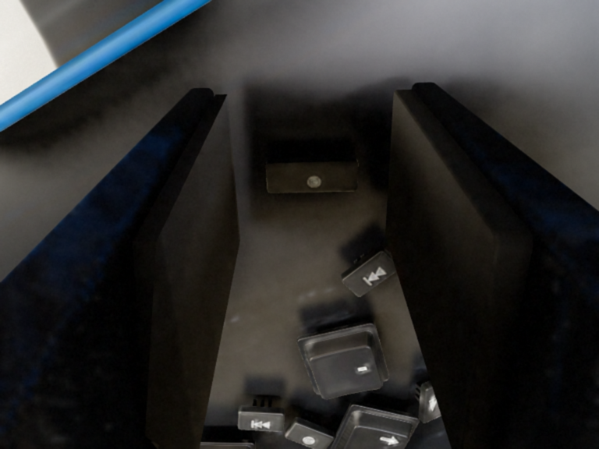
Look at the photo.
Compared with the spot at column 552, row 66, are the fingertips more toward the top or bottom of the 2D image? bottom
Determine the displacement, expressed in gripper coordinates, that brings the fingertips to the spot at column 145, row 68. left: 31 mm, up: 16 mm, forward: 10 mm
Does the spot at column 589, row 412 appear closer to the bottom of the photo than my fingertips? yes
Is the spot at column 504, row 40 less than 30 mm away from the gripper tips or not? no
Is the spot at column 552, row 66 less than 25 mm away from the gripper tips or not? no
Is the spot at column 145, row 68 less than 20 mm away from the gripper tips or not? no
